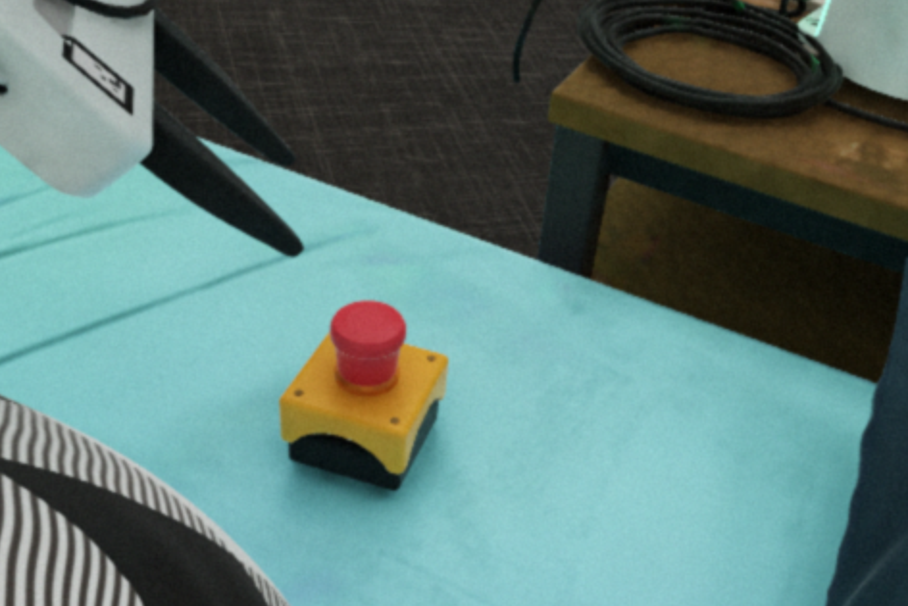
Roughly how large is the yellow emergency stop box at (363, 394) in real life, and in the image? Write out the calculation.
Physical size ≈ 8.4 cm
Endpoints: (305, 363), (429, 430)
Apparent size = sqrt((429 - 305)^2 + (430 - 363)^2) = 141 px
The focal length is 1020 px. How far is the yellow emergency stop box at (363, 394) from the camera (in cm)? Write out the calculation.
Distance from the camera = focal length * physical size / apparent size = 1020 * 8.4 / 141 = 60.8 cm
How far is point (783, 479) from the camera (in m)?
0.646
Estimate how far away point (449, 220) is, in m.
1.605
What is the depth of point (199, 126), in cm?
171.3
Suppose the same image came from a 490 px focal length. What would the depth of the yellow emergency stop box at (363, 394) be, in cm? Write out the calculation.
Distance from the camera = focal length * physical size / apparent size = 490 * 8.4 / 141 = 29.2 cm
